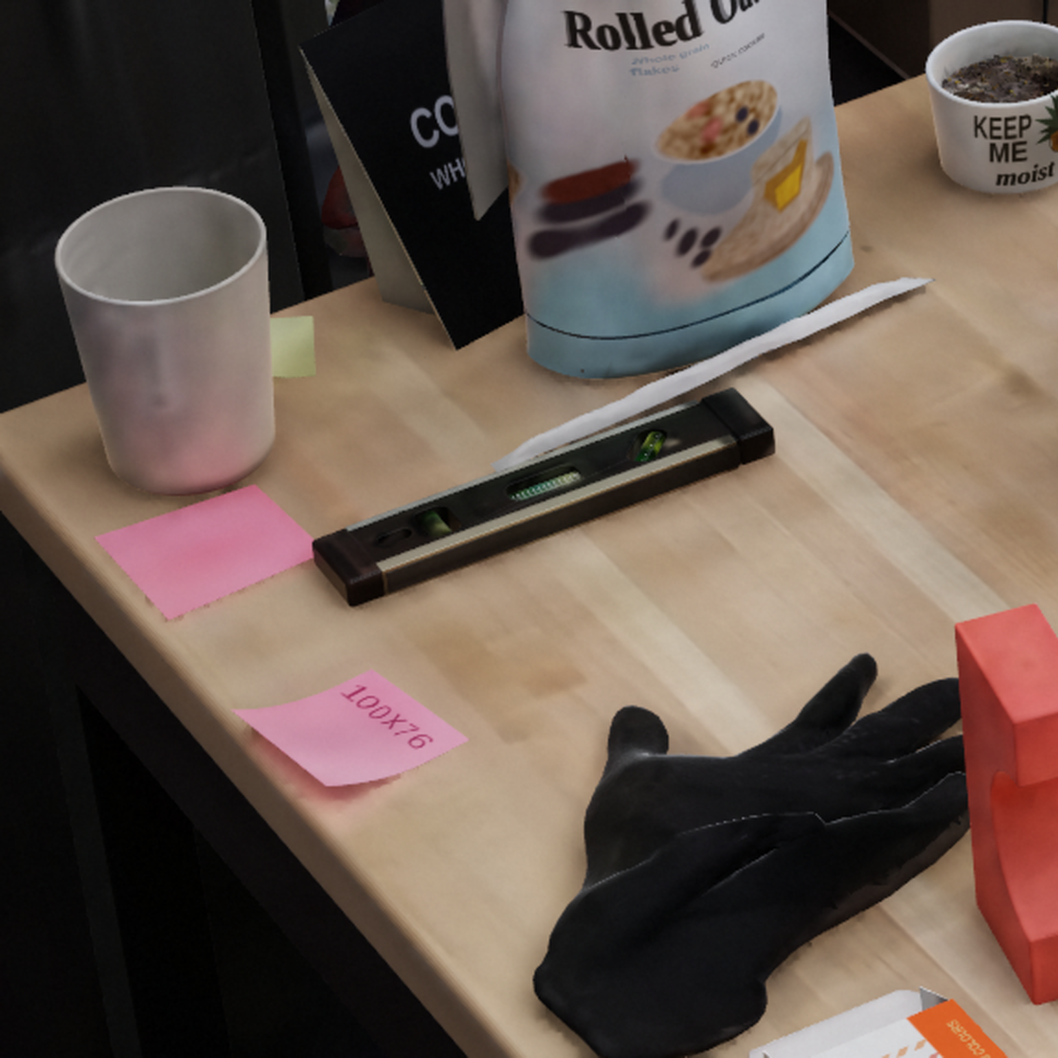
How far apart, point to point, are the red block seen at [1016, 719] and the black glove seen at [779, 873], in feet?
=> It's about 0.6 ft.
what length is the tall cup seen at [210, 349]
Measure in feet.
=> Best guess, 0.5 ft.
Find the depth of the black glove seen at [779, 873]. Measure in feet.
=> Close to 9.0 ft.
